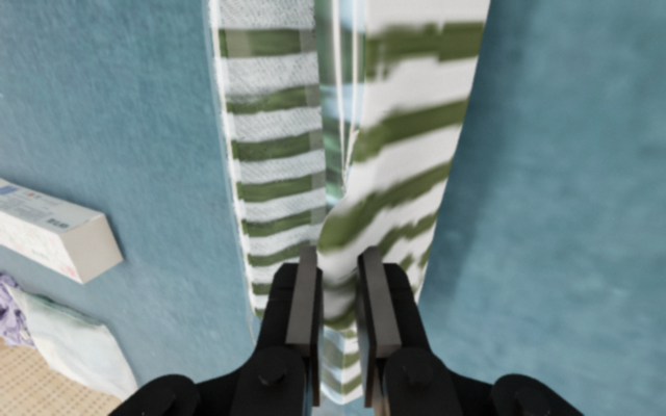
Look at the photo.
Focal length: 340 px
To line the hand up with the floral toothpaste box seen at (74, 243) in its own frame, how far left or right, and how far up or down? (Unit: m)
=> left: 0.245 m; down: 0.118 m
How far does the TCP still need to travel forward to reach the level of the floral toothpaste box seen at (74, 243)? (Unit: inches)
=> around 7.3 in
